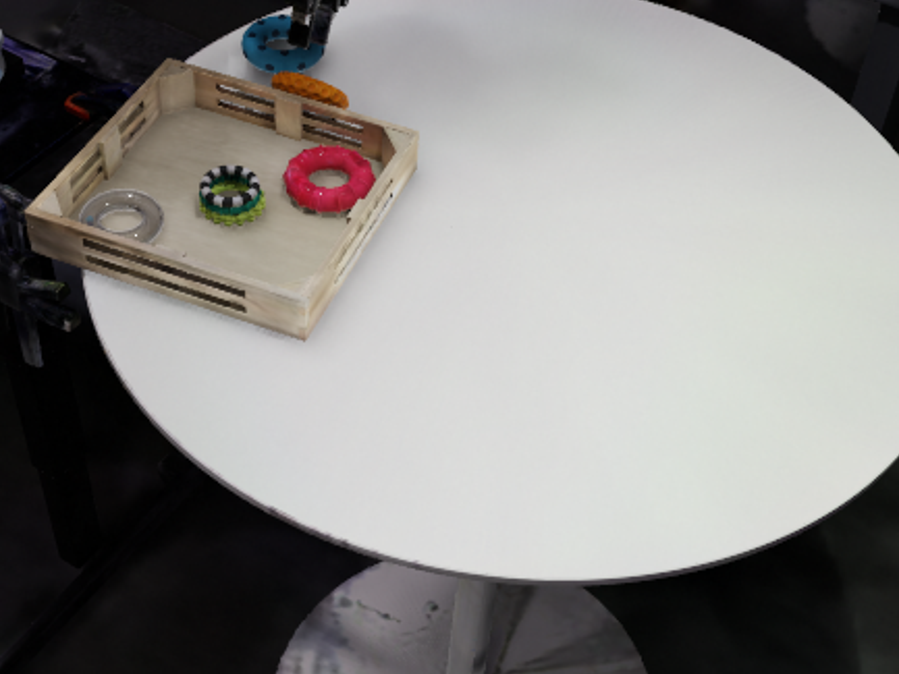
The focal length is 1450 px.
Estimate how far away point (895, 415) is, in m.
1.379
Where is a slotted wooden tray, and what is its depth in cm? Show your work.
Location: (252, 258)
Endpoints: (85, 145), (371, 239)
Size in pixels = √((371 - 85)² + (239 - 145)²) = 301 px
Physical size ≈ 31.1 cm
Distance from the camera = focal length × physical size / size in pixels = 1450 × 31.1 / 301 = 149.8 cm
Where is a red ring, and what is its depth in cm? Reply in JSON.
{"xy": [345, 198], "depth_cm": 150.5}
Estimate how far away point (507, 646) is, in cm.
235.3
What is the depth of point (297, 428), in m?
1.309
